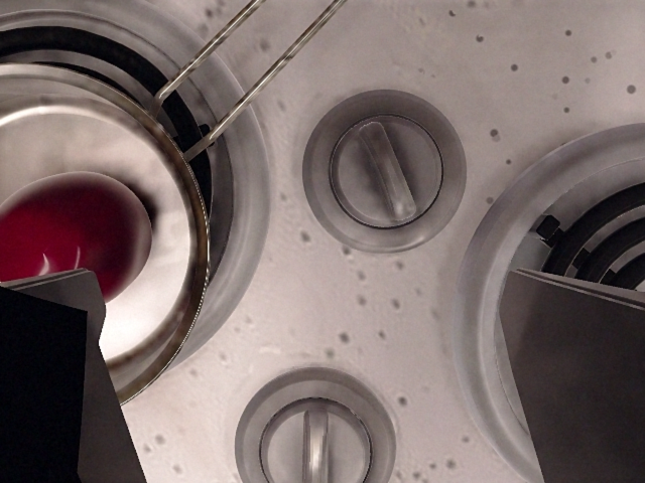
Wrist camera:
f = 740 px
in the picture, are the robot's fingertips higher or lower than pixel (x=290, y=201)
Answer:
In the picture, the robot's fingertips appear lower than pixel (x=290, y=201).
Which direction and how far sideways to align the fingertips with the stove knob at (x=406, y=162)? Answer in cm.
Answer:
Just about 3.0 centimetres right.
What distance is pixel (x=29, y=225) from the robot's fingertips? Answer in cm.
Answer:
8.3 centimetres in a straight line.
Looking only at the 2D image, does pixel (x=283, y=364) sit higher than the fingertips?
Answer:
No.
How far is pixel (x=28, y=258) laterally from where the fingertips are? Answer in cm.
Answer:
Should be 6.8 centimetres left.
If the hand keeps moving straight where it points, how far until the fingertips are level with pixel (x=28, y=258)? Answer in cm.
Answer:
3.5 centimetres forward.
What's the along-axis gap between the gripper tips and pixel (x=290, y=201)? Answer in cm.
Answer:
Around 9.1 centimetres forward.
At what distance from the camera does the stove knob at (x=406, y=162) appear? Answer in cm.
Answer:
23.1 centimetres or so.
